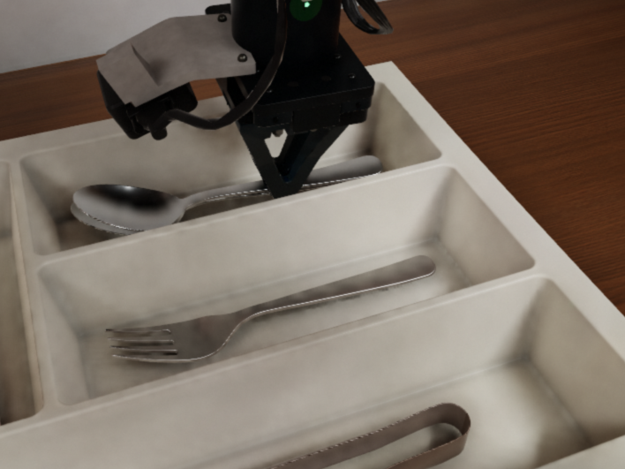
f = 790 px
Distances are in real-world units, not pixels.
how far apart the spot at pixel x=411, y=276 and the spot at pixel x=18, y=426
Reply in plain English. Answer: Approximately 22.5 centimeters.
how far apart the spot at pixel x=173, y=463 and the spot at pixel x=5, y=266
Reply in plain English. Answer: Approximately 18.3 centimeters.
how far apart the spot at pixel x=598, y=216 and the spot at pixel x=266, y=170
Reply in plain English. Answer: Approximately 21.7 centimeters.
I want to know how far the spot at pixel x=18, y=426 is from the camera. Reply in plain English. Answer: I'd say 33.3 centimeters.
Find the depth of the spot at pixel x=411, y=276. Reply in plain English. Answer: It's about 45.5 centimeters away.
I'd like the distance from the camera to the spot at pixel x=228, y=94. Reply in plain English. Answer: I'd say 42.5 centimeters.
Of the spot at pixel x=173, y=463 and the spot at pixel x=266, y=170, which lies nearer to the camera? Reply in plain English. Answer: The spot at pixel x=173, y=463 is in front.
